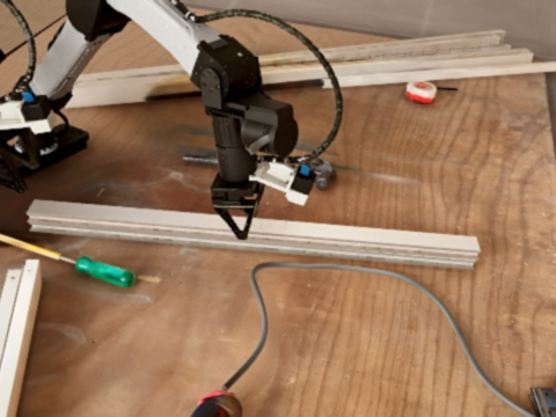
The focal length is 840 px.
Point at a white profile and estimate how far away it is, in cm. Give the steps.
Location: (294, 249)
Edge pixels: (32, 227), (473, 264)
Size in pixels = √((473 - 32)² + (264 - 227)²) = 443 px
Real size ≈ 70.9 cm
Depth = focal length · real size / size in pixels = 840 · 70.9 / 443 = 134.4 cm
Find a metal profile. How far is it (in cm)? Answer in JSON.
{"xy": [494, 70], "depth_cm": 209.5}
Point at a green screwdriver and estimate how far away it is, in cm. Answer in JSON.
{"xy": [126, 276], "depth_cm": 120.9}
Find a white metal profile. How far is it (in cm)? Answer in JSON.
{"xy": [4, 385], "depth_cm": 97.6}
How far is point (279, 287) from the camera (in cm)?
126.1
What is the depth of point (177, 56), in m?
1.176
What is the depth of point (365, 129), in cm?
176.7
